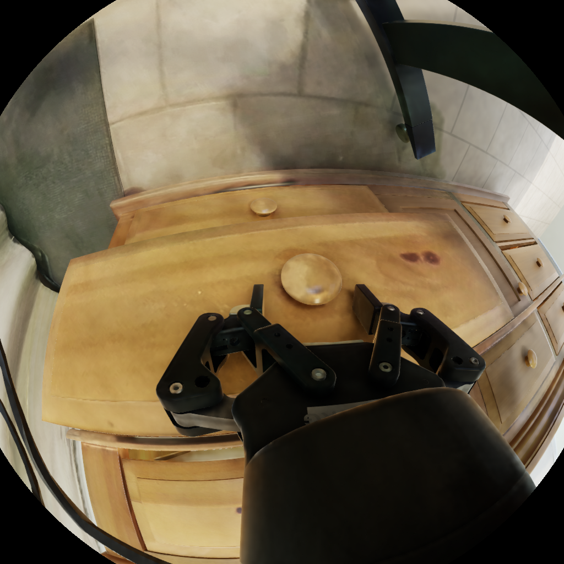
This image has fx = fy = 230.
the drawer located at (504, 386) z distance from camera (cm) = 23.7
camera-to-spot at pixel (470, 221) distance (cm) = 53.0
straight-line distance the drawer located at (504, 386) to the spot at pixel (140, 493) (cm) = 60.4
depth reading for the spot at pixel (409, 135) (cm) = 41.6
camera-nearest of the spot at pixel (497, 167) and the spot at pixel (261, 130) = spot at pixel (261, 130)
depth of the spot at pixel (140, 493) (cm) = 15.5
